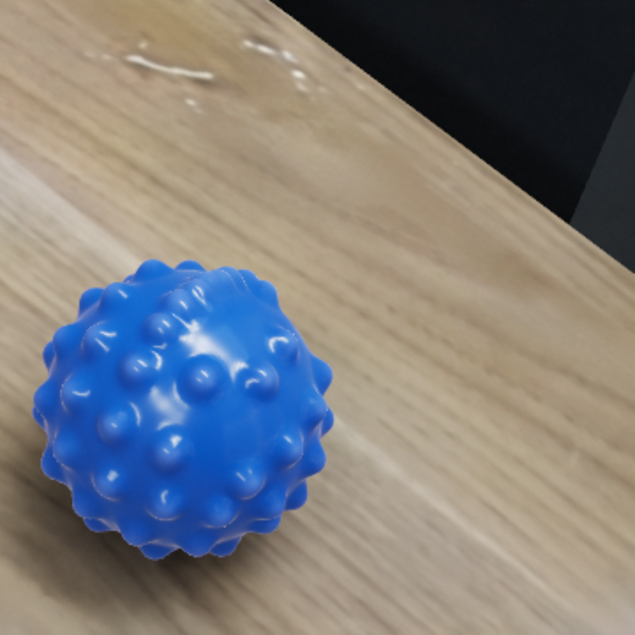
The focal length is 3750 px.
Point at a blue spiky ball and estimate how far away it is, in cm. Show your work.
Pixel: (187, 380)
Edge pixels: (95, 287), (266, 534)
Apparent span = sqrt((266 - 95)^2 + (534 - 287)^2) = 300 px
Physical span ≈ 6.1 cm
Depth = focal length * physical span / apparent span = 3750 * 6.1 / 300 = 76.2 cm
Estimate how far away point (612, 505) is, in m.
0.824
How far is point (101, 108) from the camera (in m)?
0.881
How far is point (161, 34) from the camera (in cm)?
90.5
